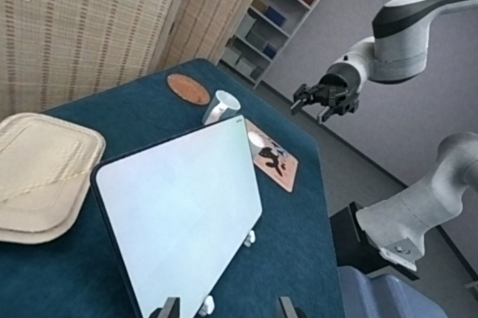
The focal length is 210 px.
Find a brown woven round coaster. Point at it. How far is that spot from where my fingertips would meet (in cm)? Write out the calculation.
Where the fingertips would meet: at (228, 314), depth ≈ 12.6 cm
Brown woven round coaster: at (193, 92), depth ≈ 70.4 cm
Ahead = object depth - fingertip depth = 70.4 - 12.6 = 57.8 cm
Right of the fingertips ≈ -13.0 cm
Down from the fingertips ≈ -25.5 cm
Straight-line distance = sqrt(ahead^2 + right^2 + down^2) = sqrt(57.8^2 + (-13.0)^2 + (-25.5)^2) = 64.5 cm
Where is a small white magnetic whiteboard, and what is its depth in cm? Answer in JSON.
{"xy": [206, 218], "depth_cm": 30.0}
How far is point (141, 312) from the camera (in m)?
0.20
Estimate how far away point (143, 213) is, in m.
0.22
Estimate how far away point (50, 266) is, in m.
0.24
